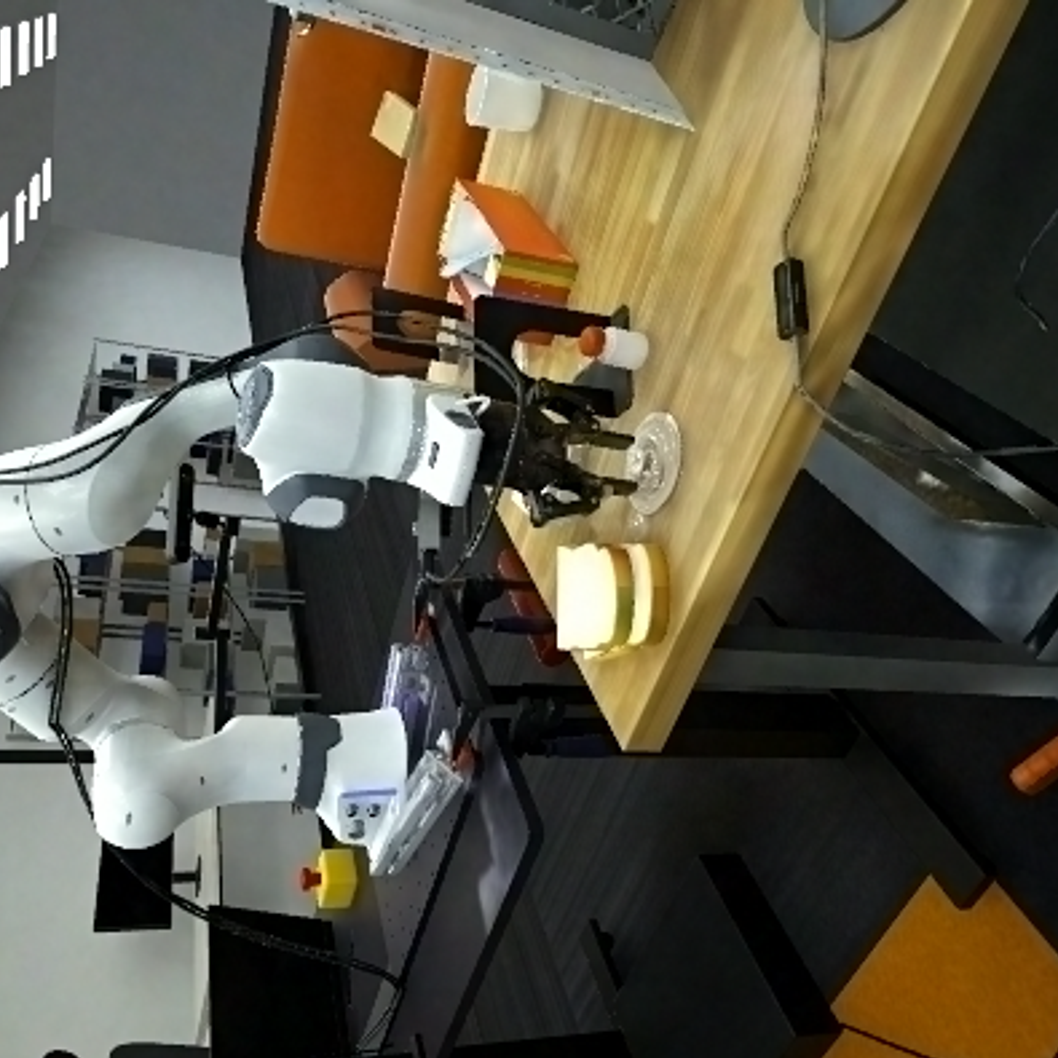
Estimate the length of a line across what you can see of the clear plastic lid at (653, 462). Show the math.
True size ≈ 9.9 cm
Edges: (653, 412), (653, 516)
Size in pixels = 516 - 412 = 104 px
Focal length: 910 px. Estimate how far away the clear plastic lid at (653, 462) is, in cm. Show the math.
Distance from the camera = focal length · true size / size in pixels = 910 · 9.9 / 104 = 86.6 cm
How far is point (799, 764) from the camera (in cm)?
164.8
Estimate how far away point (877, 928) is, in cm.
145.0
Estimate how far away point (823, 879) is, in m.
1.568
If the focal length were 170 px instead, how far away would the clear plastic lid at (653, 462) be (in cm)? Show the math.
Distance from the camera = focal length · true size / size in pixels = 170 · 9.9 / 104 = 16.2 cm
